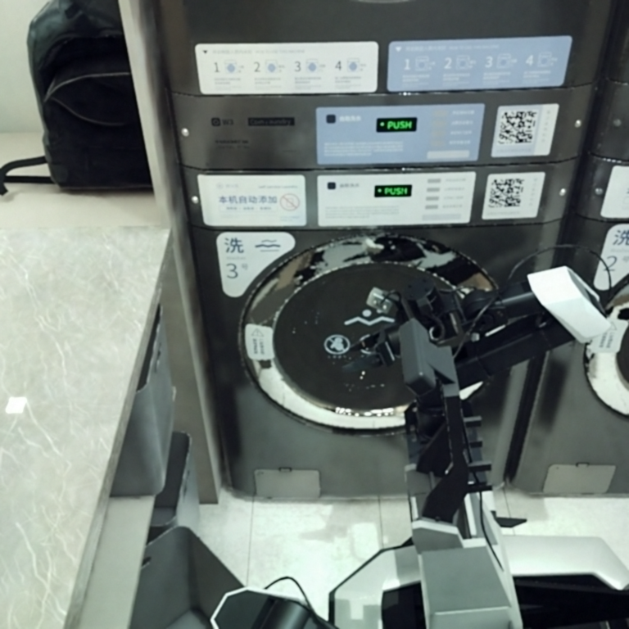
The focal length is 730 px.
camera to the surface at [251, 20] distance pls 111.9 cm
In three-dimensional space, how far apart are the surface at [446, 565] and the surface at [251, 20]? 87.5 cm
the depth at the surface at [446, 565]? 108.5 cm
